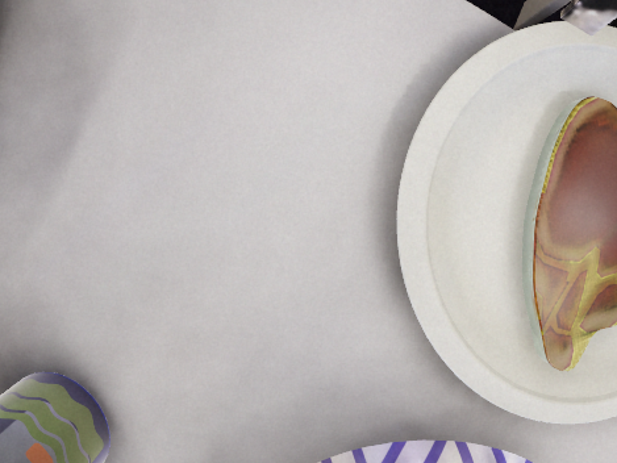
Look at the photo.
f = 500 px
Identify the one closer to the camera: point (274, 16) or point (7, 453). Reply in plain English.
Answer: Point (7, 453) is closest.
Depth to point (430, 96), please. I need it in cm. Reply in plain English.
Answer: Around 17.1 cm.
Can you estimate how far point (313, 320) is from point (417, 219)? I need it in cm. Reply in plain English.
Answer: I get 5.3 cm.
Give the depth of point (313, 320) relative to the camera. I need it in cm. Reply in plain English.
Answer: Close to 17.9 cm.
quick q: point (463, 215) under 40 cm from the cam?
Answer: yes
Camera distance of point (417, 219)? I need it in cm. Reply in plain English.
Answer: 15.9 cm, roughly.
